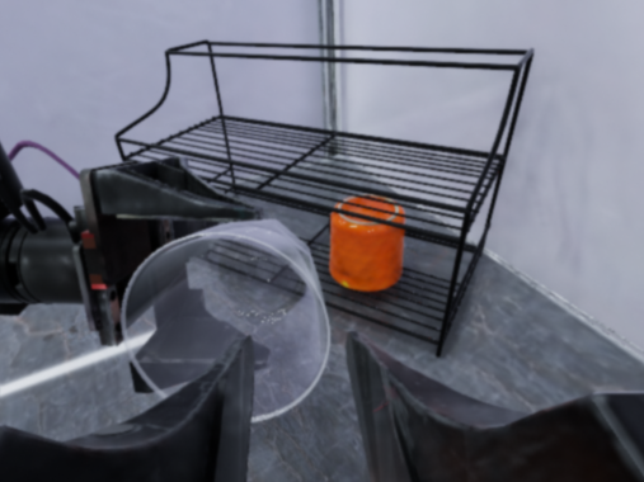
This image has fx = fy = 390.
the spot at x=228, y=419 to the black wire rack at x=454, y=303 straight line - 331 millimetres.
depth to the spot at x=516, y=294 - 475 millimetres.
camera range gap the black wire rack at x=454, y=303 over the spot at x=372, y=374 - 276 millimetres.
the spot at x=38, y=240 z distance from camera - 225 millimetres.
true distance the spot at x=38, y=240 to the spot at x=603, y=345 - 500 millimetres.
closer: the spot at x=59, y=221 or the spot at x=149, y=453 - The spot at x=149, y=453.
